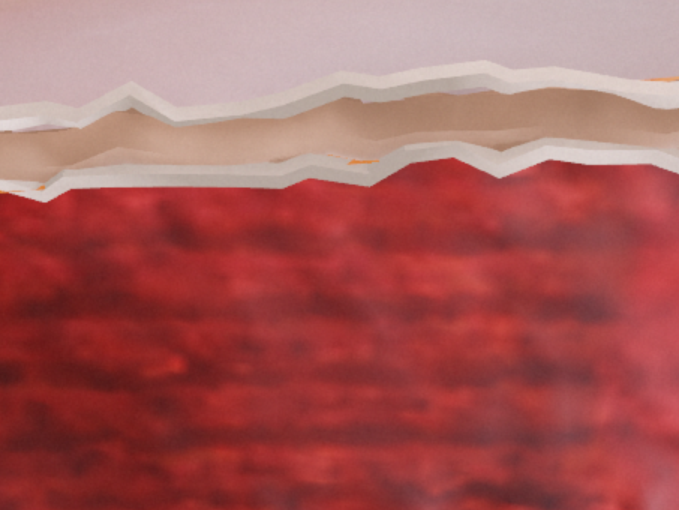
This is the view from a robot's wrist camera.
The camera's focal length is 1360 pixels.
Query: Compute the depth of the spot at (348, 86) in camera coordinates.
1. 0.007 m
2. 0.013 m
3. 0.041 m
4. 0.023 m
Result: 3.
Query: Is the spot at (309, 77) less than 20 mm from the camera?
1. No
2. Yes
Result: 1.
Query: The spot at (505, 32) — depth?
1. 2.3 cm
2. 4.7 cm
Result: 2.
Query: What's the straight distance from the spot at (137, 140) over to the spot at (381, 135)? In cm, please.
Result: 0.8 cm.
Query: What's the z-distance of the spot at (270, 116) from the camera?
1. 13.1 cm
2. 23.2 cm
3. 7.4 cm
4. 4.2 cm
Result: 4.
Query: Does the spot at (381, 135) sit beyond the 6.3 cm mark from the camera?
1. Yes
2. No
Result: 2.
